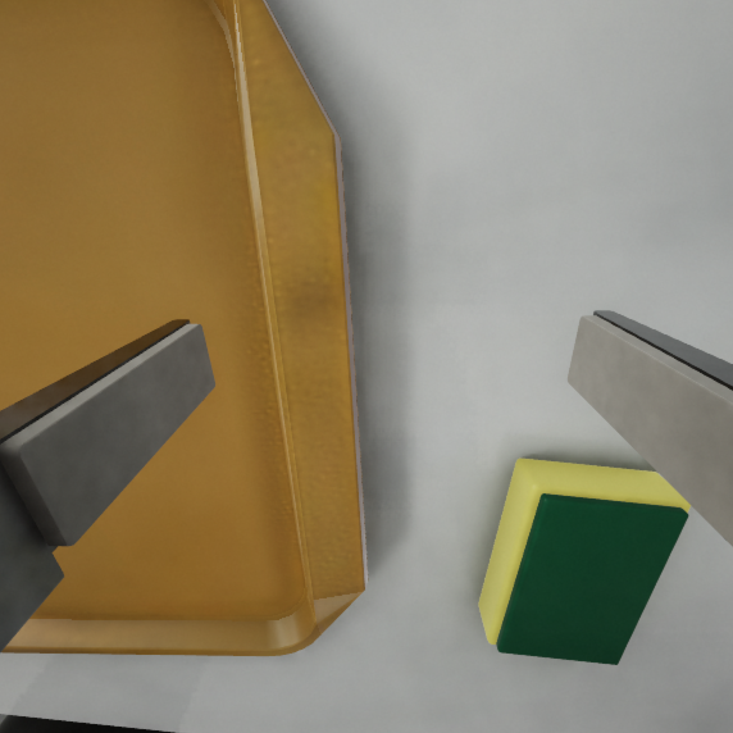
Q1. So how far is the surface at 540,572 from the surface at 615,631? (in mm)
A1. Best guess: 52 mm.

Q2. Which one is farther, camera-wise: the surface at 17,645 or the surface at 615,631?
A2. The surface at 17,645 sits farther back.

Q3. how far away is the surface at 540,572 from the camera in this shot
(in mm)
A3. Approximately 156 mm.

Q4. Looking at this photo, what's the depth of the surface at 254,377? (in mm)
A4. Around 157 mm.

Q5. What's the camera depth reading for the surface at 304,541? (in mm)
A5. 145 mm or so.

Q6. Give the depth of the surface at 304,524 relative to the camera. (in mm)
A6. Around 142 mm.

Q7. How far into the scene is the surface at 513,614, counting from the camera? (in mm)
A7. The depth is 166 mm.

